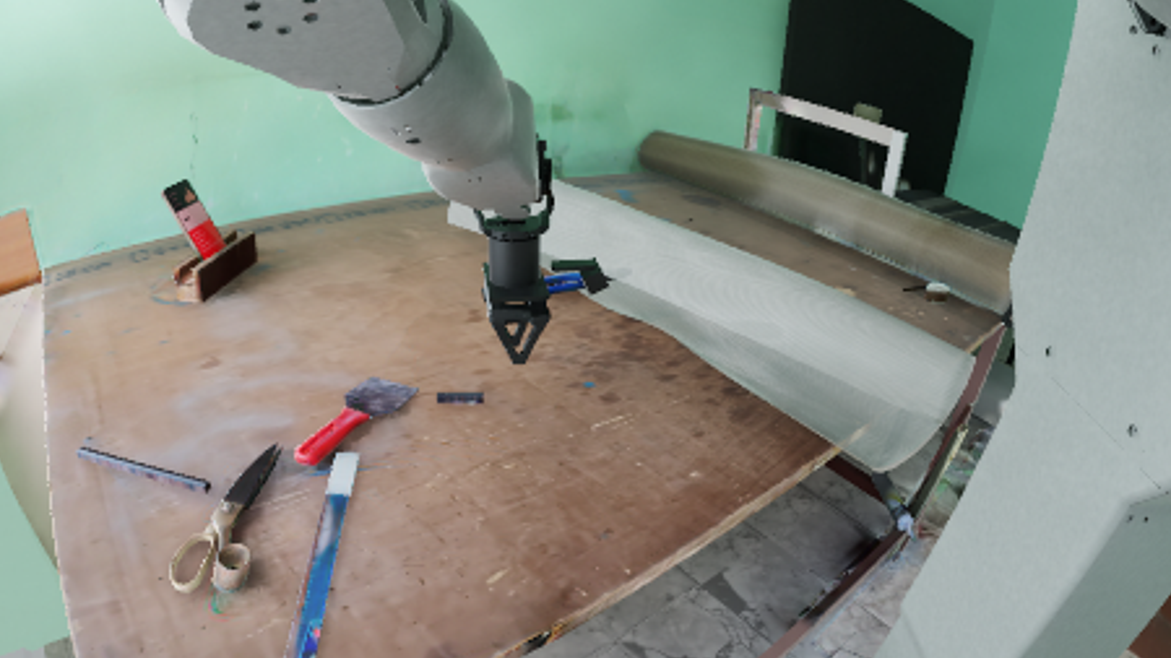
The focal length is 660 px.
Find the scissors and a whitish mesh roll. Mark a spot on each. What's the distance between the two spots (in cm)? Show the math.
Scissors: pixel (235, 557), depth: about 54.3 cm
Whitish mesh roll: pixel (860, 360), depth: about 78.8 cm
Gap across the image: about 70.4 cm
Depth gap = 78.8 - 54.3 = 24.5 cm
Distance = sqrt(gap across the image^2 + depth gap^2) = sqrt(70.4^2 + 24.5^2) = 74.5 cm
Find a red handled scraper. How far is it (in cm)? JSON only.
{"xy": [378, 394], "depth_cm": 79.5}
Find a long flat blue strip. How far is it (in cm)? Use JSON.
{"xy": [316, 609], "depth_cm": 51.7}
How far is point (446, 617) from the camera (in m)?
0.533
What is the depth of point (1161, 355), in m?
0.298
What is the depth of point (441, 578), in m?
0.568
